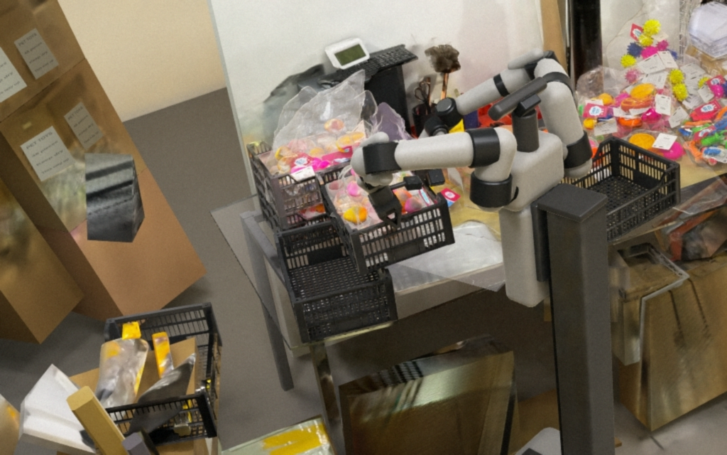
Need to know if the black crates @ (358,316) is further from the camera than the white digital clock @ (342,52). no
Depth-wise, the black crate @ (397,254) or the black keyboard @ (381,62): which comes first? Pretty sure it's the black crate.
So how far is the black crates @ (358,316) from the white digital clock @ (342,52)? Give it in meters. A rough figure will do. The distance is about 1.1 metres.
